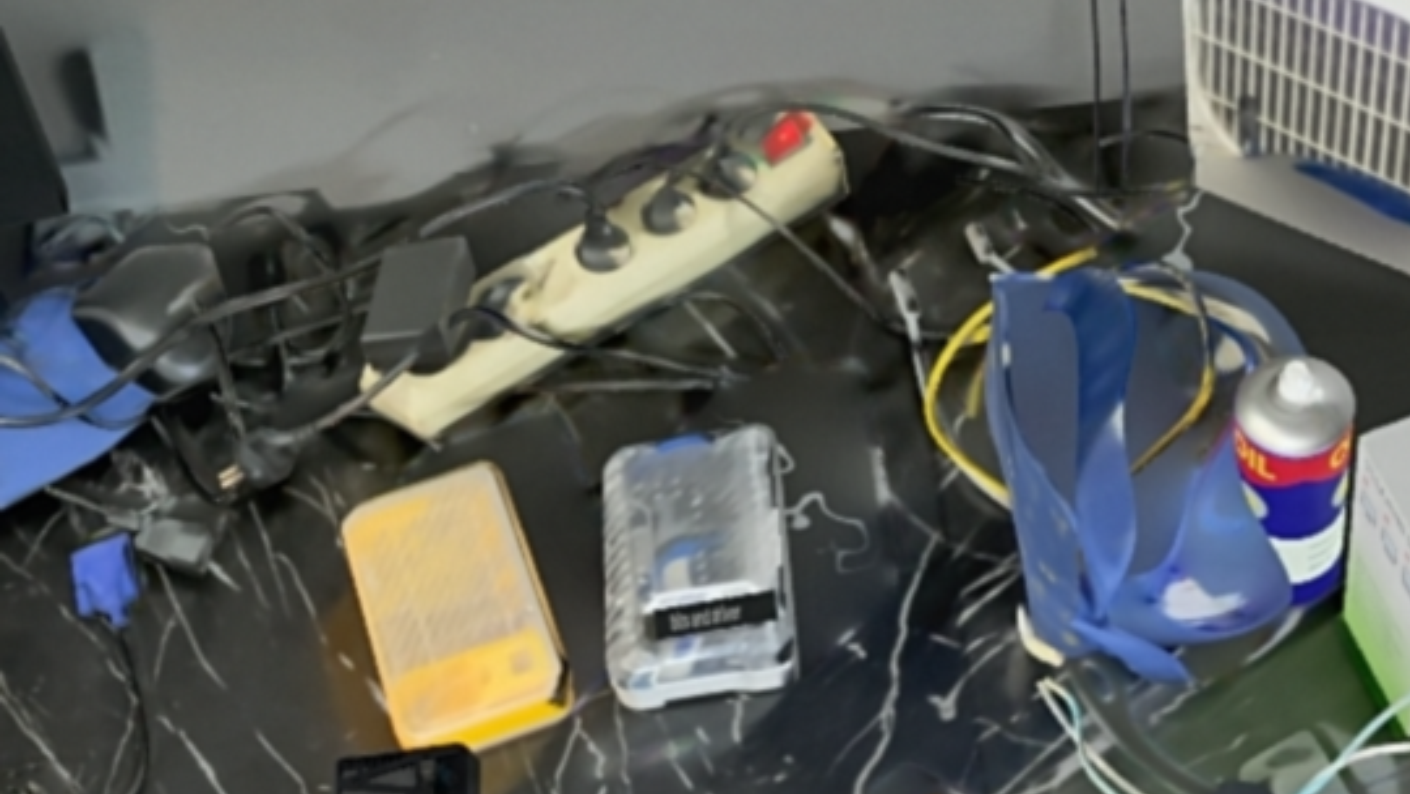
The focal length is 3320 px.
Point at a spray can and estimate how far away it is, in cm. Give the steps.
Location: (1270, 416)
Edges: (1240, 480), (1346, 480)
Apparent span = 1346 - 1240 = 106 px
Physical span ≈ 5.8 cm
Depth = focal length * physical span / apparent span = 3320 * 5.8 / 106 = 181.7 cm
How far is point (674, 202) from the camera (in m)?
2.01
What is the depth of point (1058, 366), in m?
1.90
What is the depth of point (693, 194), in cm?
203.0
